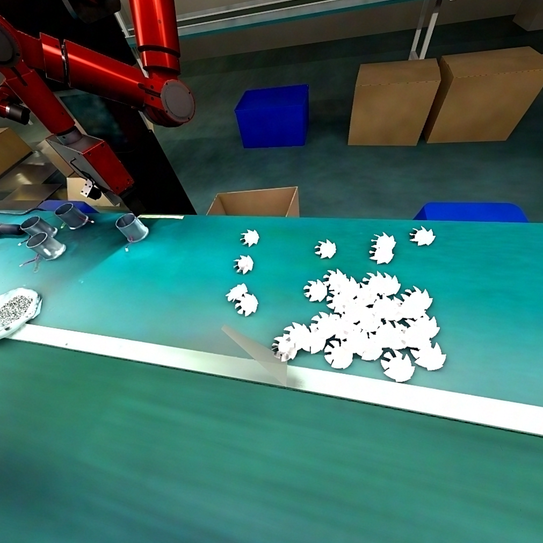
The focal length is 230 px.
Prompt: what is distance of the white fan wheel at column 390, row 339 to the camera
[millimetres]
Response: Approximately 360 millimetres

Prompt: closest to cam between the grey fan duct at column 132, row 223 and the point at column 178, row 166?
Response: The grey fan duct at column 132, row 223

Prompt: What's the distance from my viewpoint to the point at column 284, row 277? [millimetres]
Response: Approximately 481 millimetres

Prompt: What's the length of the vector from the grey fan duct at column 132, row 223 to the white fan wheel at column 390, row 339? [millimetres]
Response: Approximately 621 millimetres

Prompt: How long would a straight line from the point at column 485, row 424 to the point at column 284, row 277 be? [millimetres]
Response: Approximately 365 millimetres

